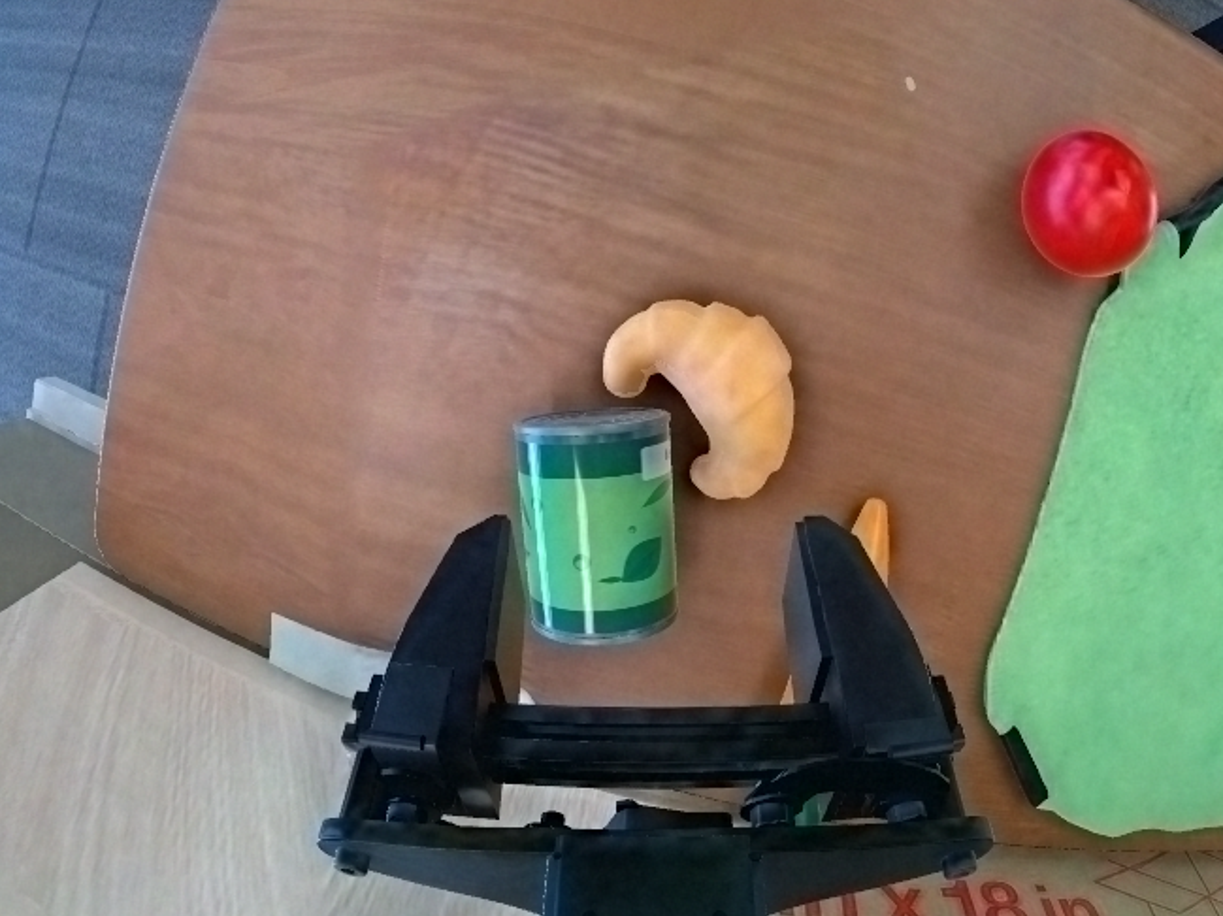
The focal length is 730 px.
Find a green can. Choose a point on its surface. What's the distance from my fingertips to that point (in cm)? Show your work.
Where the fingertips would meet: pixel (654, 556), depth ≈ 14.0 cm
Green can: pixel (615, 477), depth ≈ 18.7 cm
Forward = object depth - fingertip depth = 18.7 - 14.0 = 4.7 cm
Right of the fingertips ≈ -1.0 cm
Down from the fingertips ≈ -1.1 cm
Straight-line distance = √(forward² + right² + down²) = √(4.7² + (-1.0)² + (-1.1)²) = 4.9 cm
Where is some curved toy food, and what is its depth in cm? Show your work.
Position in the image: (745, 404)
Edge pixels: (646, 309), (783, 461)
Size in the image = √((783 - 646)² + (461 - 309)²) = 205 px
Real size ≈ 6.0 cm
Depth = focal length · real size / size in the image = 730 · 6.0 / 205 = 21.4 cm
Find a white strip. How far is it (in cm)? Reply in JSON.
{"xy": [321, 670], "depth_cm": 23.7}
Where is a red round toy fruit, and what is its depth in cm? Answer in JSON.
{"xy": [1071, 202], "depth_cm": 18.0}
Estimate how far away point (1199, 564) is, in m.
0.227
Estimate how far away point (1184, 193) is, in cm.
21.4
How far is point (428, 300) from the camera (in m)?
0.226
